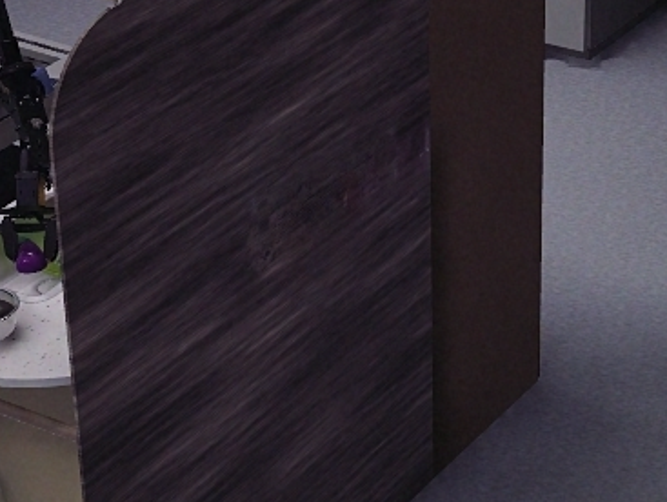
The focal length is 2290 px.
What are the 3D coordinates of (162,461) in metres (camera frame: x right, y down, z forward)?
(-0.204, 0.251, 2.744)

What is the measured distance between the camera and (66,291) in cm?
249.6

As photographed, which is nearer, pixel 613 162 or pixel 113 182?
pixel 113 182

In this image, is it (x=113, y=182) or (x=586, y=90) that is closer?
(x=113, y=182)

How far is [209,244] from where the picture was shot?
2712 millimetres

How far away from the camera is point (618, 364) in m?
3.641

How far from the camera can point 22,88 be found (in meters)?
2.902

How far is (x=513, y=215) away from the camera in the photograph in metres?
3.385

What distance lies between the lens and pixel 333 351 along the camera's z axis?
9.936 feet

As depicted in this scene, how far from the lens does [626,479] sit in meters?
3.362

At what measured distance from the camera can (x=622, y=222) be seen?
4.057m

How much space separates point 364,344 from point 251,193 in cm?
41.1

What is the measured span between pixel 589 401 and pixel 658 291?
1.196 ft

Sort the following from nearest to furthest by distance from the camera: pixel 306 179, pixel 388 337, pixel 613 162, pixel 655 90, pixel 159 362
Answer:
pixel 159 362 → pixel 306 179 → pixel 388 337 → pixel 613 162 → pixel 655 90

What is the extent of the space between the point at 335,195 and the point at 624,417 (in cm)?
79.6

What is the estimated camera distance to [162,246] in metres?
2.630

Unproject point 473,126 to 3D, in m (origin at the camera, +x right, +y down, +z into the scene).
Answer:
(0.197, -0.175, 3.207)

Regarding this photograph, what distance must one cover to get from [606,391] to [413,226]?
1.966ft

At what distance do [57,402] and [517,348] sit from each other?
93.8 cm

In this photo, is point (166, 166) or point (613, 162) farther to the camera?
point (613, 162)

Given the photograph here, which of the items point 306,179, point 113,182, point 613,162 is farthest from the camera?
point 613,162

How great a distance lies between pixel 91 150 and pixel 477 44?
2.771 ft

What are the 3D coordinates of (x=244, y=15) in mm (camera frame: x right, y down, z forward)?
(-104, -274, 2653)
